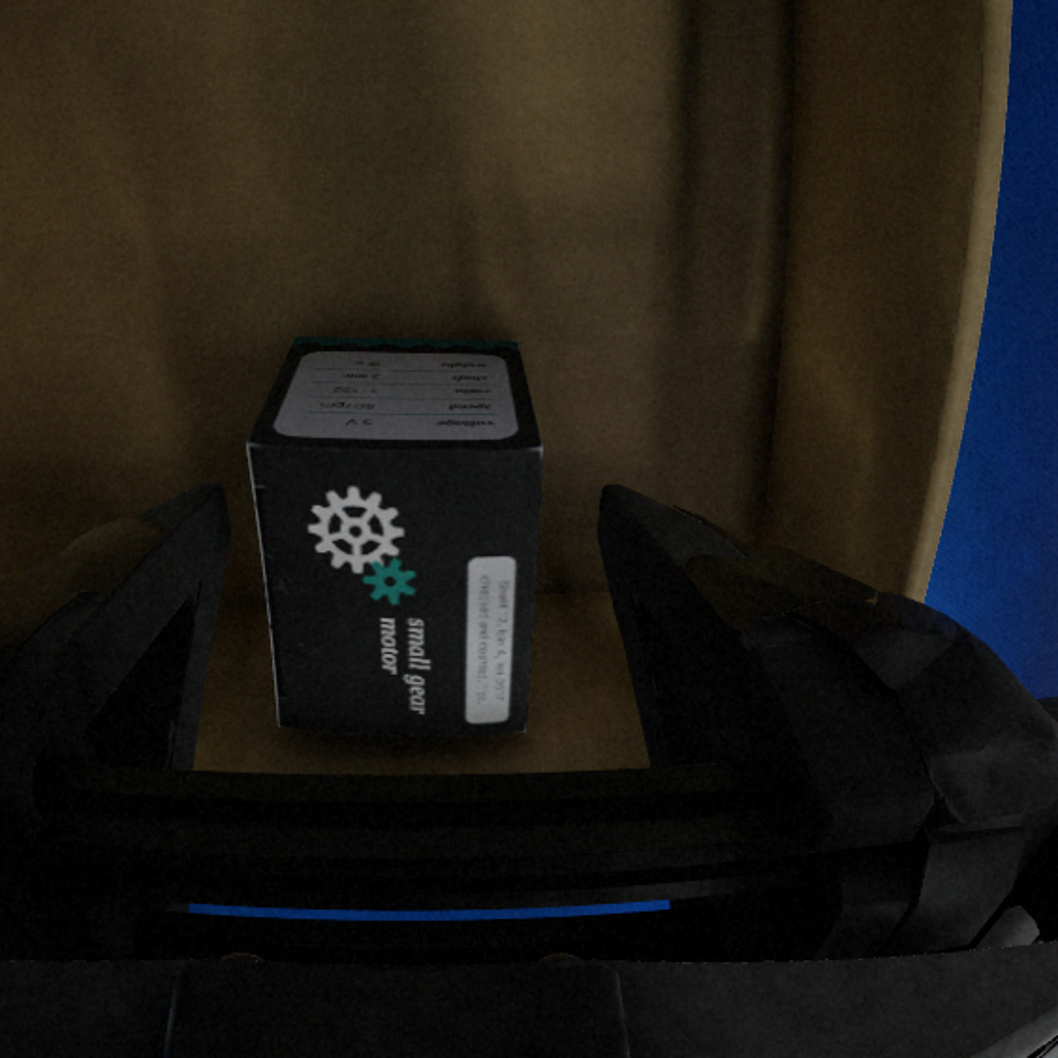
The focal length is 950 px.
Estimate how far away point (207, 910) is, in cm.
27.3
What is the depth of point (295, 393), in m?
0.163
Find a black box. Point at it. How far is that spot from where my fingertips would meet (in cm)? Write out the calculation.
Where the fingertips would meet: at (412, 500), depth ~ 16.3 cm
Black box: at (367, 560), depth ~ 15.2 cm
Forward = object depth - fingertip depth = 15.2 - 16.3 = -1.1 cm
Right of the fingertips ~ -0.7 cm
Down from the fingertips ~ 0.9 cm
Total distance = sqrt(forward**2 + right**2 + down**2) = sqrt((-1.1)**2 + (-0.7)**2 + 0.9**2) = 1.6 cm
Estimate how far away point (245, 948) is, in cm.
10.3
